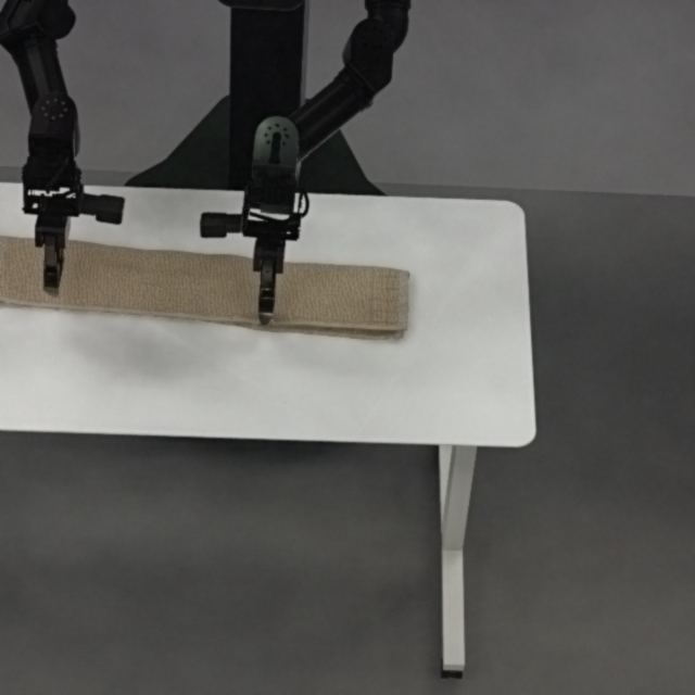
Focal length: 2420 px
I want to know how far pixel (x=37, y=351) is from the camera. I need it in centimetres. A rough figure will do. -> 438 cm
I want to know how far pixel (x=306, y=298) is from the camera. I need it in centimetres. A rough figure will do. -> 448 cm
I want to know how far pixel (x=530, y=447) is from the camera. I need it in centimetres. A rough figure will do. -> 530 cm
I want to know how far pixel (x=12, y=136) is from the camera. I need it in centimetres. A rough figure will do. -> 581 cm
